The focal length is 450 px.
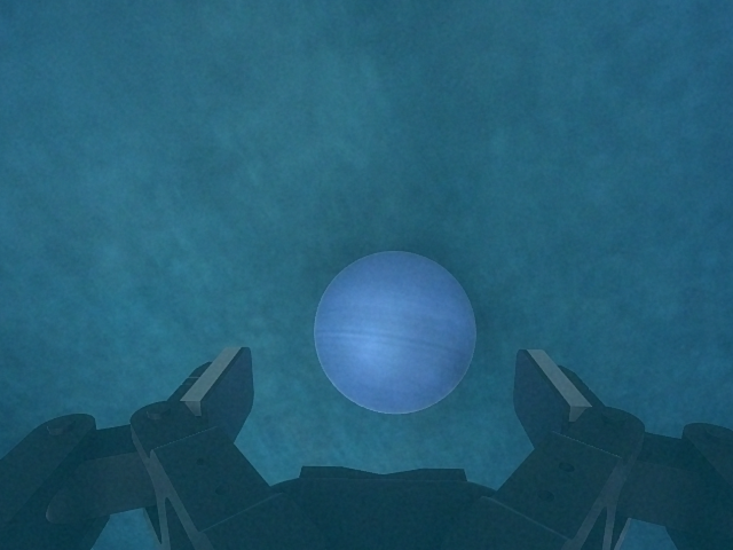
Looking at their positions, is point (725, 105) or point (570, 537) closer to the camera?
point (570, 537)

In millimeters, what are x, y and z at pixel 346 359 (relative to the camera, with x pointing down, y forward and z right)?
(29, 155, -7)

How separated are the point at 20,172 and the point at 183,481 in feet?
0.614

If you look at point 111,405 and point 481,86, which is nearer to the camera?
point 481,86

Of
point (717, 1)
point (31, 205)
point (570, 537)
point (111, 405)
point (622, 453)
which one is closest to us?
point (570, 537)

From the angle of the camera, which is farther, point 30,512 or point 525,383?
point 525,383

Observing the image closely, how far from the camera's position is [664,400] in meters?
0.228

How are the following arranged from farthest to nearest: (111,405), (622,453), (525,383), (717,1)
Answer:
(111,405) → (717,1) → (525,383) → (622,453)

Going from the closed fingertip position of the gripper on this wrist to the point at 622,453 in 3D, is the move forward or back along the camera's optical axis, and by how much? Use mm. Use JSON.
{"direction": "back", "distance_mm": 65}

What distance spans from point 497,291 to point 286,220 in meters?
0.101

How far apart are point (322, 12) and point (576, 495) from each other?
0.557ft

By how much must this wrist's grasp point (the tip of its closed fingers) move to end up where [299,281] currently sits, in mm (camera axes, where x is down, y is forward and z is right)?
(-28, 57, -36)

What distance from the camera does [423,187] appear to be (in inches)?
7.48

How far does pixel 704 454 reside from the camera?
87 mm

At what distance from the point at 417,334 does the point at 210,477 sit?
8.8cm

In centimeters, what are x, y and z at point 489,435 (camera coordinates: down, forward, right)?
(8.6, 24.1, 6.6)

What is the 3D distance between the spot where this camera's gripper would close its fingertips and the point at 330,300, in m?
0.031

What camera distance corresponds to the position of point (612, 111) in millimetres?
176

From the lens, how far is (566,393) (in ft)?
0.367

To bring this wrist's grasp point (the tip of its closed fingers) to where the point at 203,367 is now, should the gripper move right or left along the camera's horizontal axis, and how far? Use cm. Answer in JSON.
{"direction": "left", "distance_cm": 5.5}

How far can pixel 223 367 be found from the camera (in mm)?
127

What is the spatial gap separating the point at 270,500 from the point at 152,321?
7.07 inches

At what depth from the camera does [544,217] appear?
7.60 inches

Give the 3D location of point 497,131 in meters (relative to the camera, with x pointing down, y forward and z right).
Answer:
(-0.057, 0.180, 0.052)

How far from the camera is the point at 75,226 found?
0.664 ft

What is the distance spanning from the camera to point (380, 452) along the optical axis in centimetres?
24.8

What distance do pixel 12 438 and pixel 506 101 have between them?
310 millimetres
